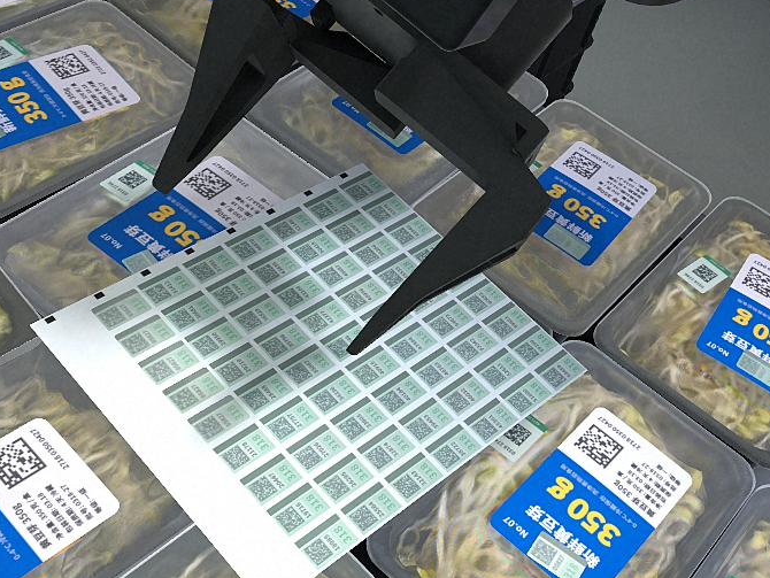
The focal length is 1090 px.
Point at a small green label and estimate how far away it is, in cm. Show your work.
Location: (228, 414)
Endpoints: (196, 431), (240, 405)
Size in the image = √((240 - 196)² + (431 - 405)²) = 51 px
True size ≈ 2.5 cm
Distance from the camera = focal length · true size / size in the image = 1090 · 2.5 / 51 = 53.4 cm
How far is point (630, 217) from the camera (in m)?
0.657
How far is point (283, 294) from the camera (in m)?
0.558
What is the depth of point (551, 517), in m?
0.513
